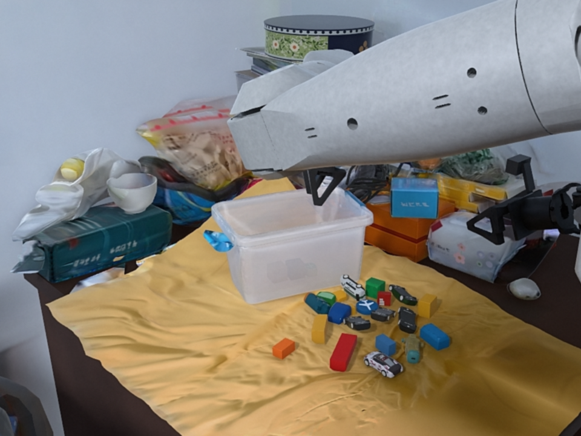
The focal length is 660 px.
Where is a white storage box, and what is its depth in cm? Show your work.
Position in the image: (275, 254)
Edges: (226, 254), (364, 231)
Size in pixels = √((364 - 226)² + (254 - 231)²) = 140 px
Physical size ≈ 25.7 cm
Distance = focal length · physical size / size in pixels = 660 · 25.7 / 140 = 121.2 cm
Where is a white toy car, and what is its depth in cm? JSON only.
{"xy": [375, 358], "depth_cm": 101.4}
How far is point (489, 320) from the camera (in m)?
1.153
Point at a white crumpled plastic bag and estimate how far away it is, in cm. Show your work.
Position in the image: (71, 184)
Edges: (16, 228), (120, 155)
Size in pixels = √((120 - 16)² + (228 - 155)²) = 127 px
Physical size ≈ 24.8 cm
Distance = focal length · physical size / size in pixels = 660 · 24.8 / 127 = 128.9 cm
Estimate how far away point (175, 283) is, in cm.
124.4
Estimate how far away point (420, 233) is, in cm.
135.1
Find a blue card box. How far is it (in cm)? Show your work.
Position in the image: (407, 202)
Edges: (390, 197), (438, 199)
Size in pixels = √((438 - 390)² + (199 - 197)²) = 48 px
Physical size ≈ 9.7 cm
Distance = focal length · physical size / size in pixels = 660 · 9.7 / 48 = 133.4 cm
